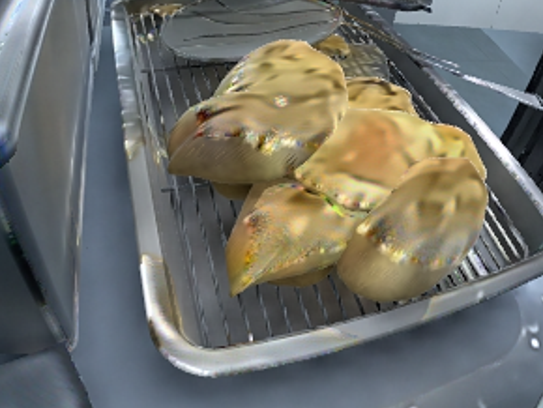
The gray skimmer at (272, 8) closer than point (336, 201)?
No
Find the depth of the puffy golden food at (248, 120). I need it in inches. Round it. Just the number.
9
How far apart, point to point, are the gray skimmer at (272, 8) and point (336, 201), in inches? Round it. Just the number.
10
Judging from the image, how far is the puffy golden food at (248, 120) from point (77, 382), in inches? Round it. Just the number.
6
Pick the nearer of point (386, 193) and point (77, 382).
point (77, 382)
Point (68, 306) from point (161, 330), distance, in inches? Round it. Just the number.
2
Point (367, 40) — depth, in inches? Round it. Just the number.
18
